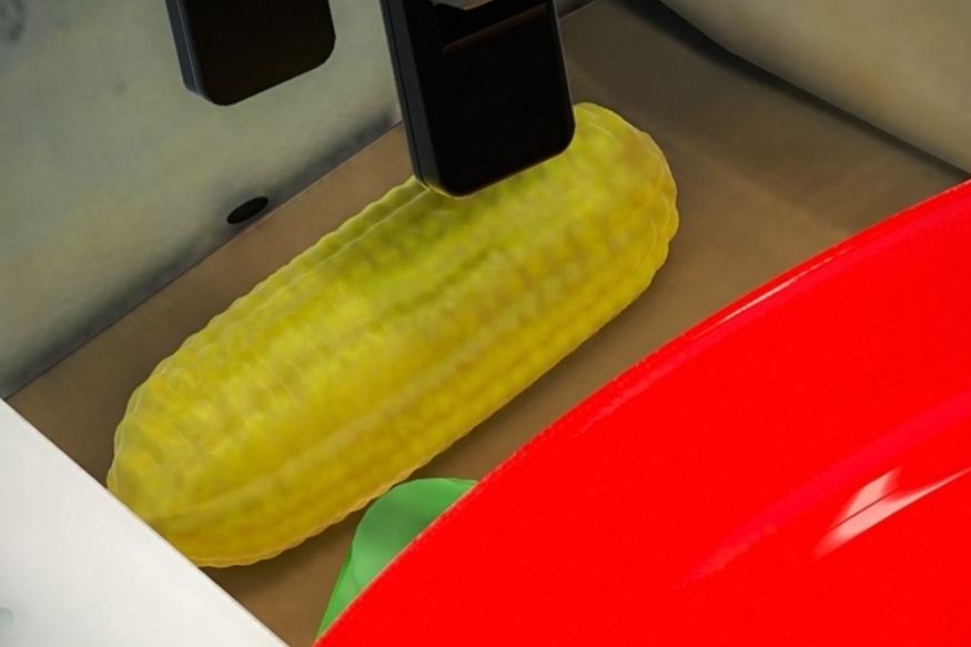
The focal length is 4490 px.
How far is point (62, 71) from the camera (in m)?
0.654
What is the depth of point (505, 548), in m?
0.354
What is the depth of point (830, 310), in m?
0.366
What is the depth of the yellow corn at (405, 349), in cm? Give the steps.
Physical size ~ 3.2 cm
Opposite edges: (323, 236), (466, 433)
Size in the image = sqrt((466 - 323)**2 + (433 - 236)**2) = 243 px
Distance from the camera = focal length * physical size / size in the image = 4490 * 3.2 / 243 = 59.1 cm
